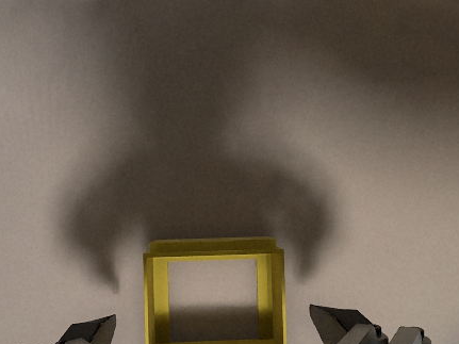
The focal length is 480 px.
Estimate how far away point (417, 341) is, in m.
0.14
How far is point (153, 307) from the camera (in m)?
0.24
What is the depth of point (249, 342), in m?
0.24
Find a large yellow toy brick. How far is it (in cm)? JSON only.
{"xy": [272, 327], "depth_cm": 24.6}
